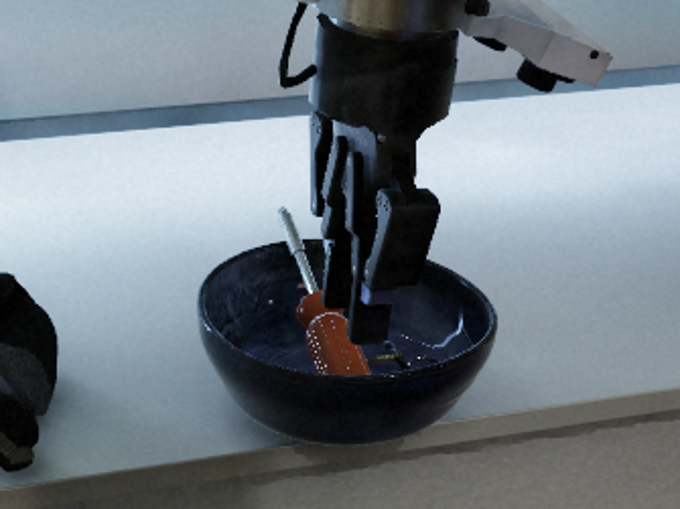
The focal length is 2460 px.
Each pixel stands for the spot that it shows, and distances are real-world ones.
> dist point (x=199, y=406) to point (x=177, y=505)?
roughly 0.07 meters
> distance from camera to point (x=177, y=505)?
I'd say 1.47 meters.
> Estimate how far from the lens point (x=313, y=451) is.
The depth is 1.47 meters.
